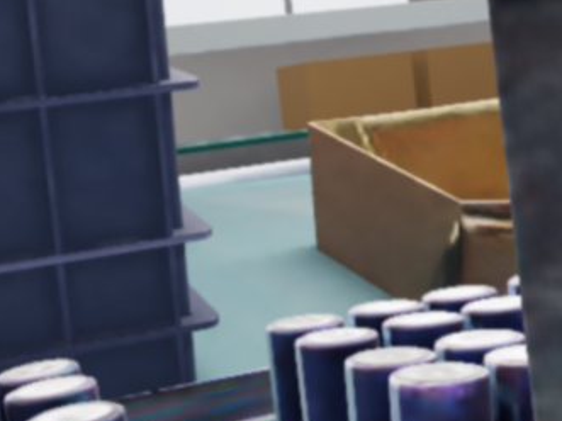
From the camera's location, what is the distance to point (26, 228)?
56.3cm

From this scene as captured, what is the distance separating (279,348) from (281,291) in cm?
24.7

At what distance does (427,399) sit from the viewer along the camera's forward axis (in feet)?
1.292

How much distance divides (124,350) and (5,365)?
0.061m

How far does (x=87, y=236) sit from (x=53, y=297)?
3.4 cm

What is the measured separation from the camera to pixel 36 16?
1.783 feet

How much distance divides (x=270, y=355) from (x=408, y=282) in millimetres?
203

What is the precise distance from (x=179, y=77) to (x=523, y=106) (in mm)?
385

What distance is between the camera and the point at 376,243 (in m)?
0.743

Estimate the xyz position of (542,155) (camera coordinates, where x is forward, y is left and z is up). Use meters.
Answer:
(0.206, -0.046, 0.010)

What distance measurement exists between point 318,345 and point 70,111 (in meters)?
0.175

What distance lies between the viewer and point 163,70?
57.1cm

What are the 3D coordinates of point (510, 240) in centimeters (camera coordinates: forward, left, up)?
(64.6, -12.7, -1.6)

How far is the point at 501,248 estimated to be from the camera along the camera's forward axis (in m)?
0.645

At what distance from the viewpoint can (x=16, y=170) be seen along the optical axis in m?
0.556

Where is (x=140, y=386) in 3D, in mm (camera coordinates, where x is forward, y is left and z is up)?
(601, 72, -90)

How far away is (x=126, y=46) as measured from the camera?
1.841ft

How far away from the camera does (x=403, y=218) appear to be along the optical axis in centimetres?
69.9
